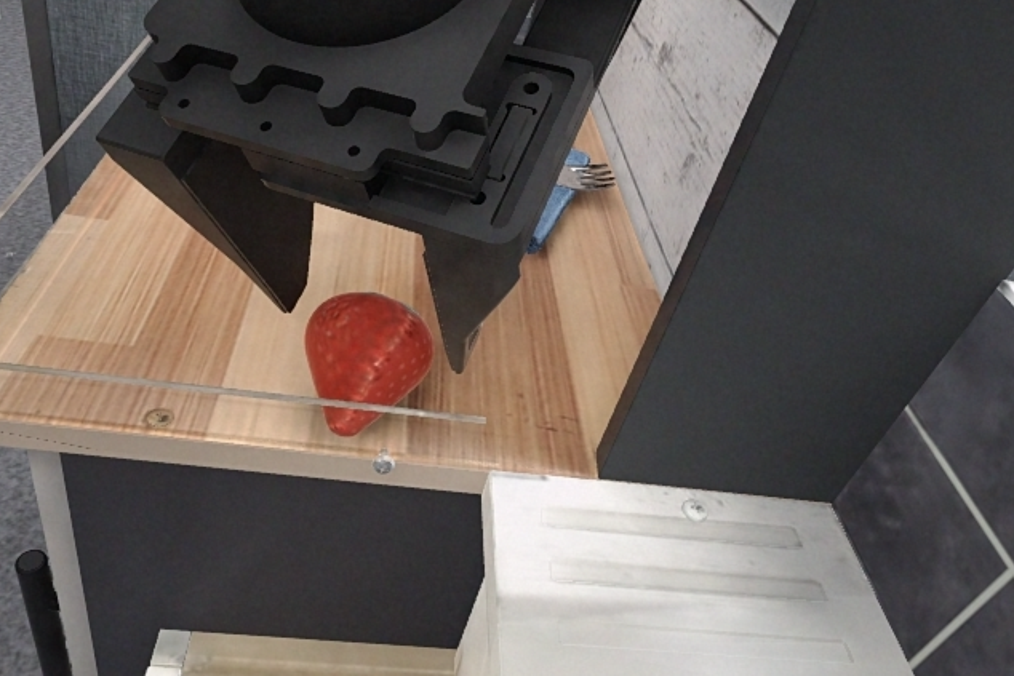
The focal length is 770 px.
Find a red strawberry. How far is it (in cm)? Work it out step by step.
Location: (362, 345)
Opposite edges: (304, 340), (433, 355)
Size in the image = √((433 − 304)² + (355 − 340)²) = 130 px
True size ≈ 4.0 cm
Depth = focal length × true size ÷ size in the image = 770 × 4.0 ÷ 130 = 23.7 cm
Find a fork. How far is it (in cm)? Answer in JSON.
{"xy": [574, 184], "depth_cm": 39.9}
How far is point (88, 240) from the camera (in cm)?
29.5
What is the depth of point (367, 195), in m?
0.155
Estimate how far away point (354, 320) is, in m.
0.232
